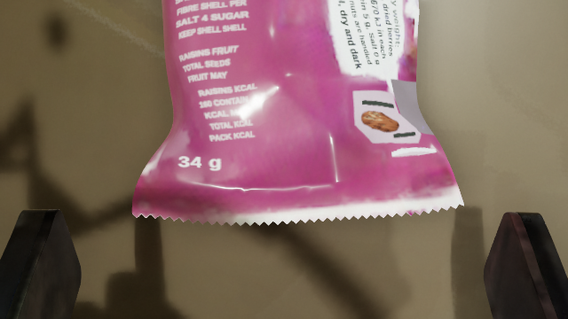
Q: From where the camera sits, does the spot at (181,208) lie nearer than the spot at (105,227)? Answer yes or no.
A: yes
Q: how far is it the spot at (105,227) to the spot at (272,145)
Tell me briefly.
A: Approximately 3.2 inches.
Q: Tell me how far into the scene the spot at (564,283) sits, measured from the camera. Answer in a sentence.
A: I'd estimate 4.0 inches.
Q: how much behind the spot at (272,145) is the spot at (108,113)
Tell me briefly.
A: About 1.9 inches further away.
